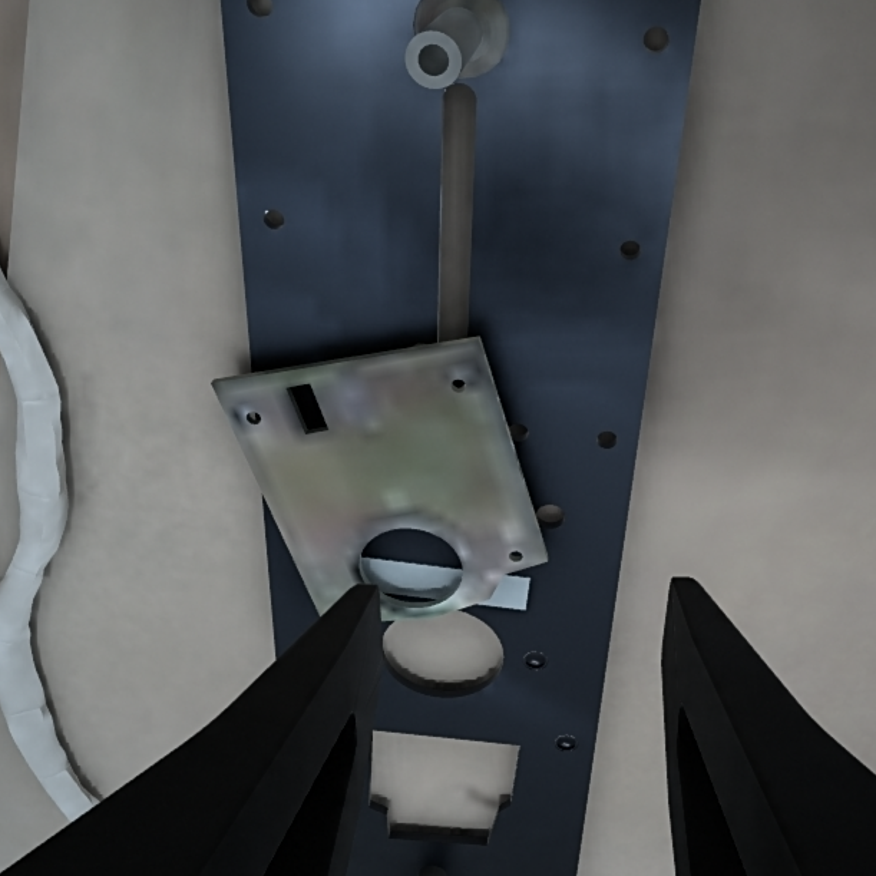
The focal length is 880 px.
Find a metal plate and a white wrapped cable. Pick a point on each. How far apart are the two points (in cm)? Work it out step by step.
Metal plate: at (390, 478), depth ≈ 16.6 cm
White wrapped cable: at (25, 697), depth ≈ 20.1 cm
Gap in the image plane ≈ 10.7 cm
Depth gap = 20.1 − 16.6 = 3.5 cm
Straight-line distance = √(gap in the image plane² + depth gap²) = √(10.7² + 3.5²) = 11.3 cm
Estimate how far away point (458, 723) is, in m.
0.20
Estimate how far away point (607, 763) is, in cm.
21.3
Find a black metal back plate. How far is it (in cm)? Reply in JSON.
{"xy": [370, 194], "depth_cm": 14.7}
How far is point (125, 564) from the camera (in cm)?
19.0
